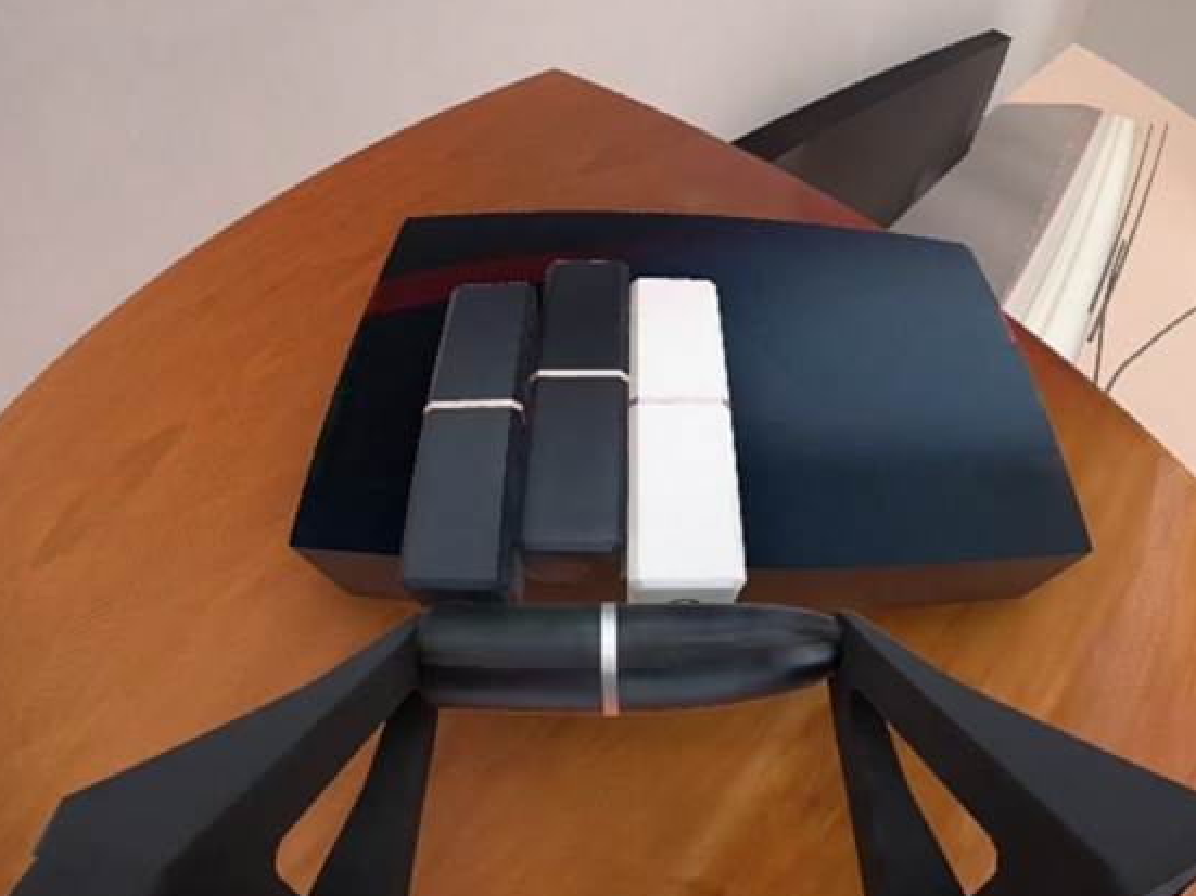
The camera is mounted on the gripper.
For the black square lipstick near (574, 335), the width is 2.0 centimetres.
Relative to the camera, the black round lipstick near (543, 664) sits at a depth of 9.1 centimetres.
